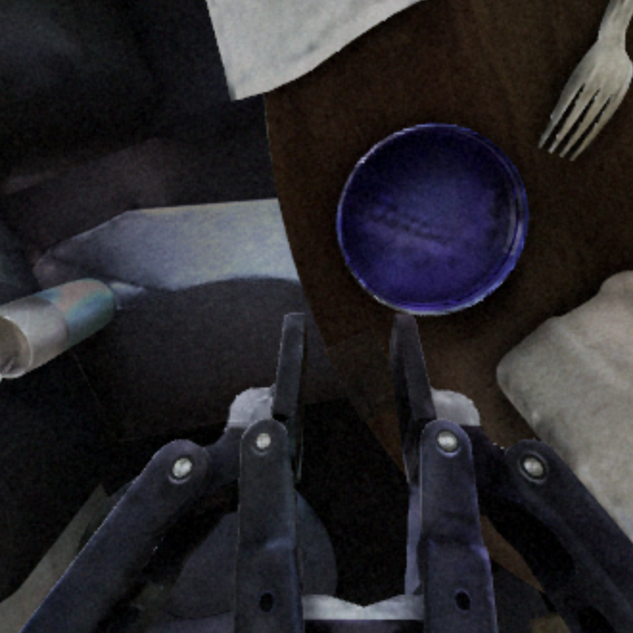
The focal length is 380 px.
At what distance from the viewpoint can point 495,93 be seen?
0.167m

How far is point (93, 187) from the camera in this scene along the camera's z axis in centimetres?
91.1

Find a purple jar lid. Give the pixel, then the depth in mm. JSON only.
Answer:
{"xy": [405, 236], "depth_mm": 192}

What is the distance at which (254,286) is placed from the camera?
943mm

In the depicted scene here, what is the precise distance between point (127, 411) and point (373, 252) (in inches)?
44.91

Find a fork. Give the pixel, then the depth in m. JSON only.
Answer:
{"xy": [591, 71], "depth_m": 0.150}

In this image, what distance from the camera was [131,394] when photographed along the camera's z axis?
112.6 centimetres

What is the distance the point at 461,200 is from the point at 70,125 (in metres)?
0.707

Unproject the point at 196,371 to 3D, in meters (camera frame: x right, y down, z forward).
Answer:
(-0.315, 0.128, 1.062)

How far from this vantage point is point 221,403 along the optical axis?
1089 mm

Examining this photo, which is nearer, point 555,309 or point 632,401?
point 632,401

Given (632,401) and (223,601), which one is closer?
(632,401)

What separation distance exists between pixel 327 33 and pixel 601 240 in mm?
174

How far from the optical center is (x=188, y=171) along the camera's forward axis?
85.8cm

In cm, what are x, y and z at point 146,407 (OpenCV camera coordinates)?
(-46.8, 23.3, 113.5)

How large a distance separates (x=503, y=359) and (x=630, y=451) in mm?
82

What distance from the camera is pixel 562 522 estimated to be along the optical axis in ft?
0.279

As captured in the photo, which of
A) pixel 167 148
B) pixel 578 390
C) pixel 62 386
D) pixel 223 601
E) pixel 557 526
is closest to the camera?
pixel 557 526

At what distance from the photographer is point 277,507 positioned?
0.292 ft
